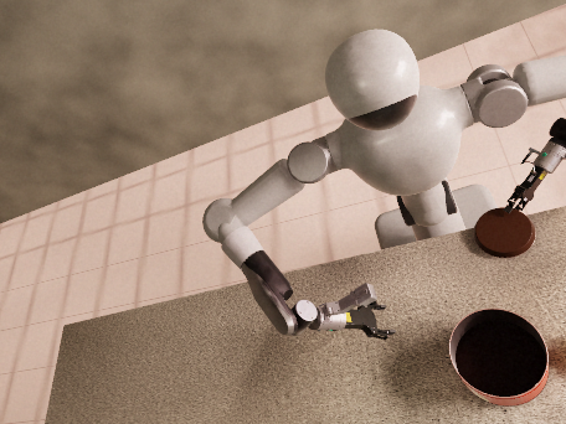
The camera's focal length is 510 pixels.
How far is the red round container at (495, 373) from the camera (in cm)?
118.3
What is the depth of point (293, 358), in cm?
154.0
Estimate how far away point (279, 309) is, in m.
1.226
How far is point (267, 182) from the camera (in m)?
1.345
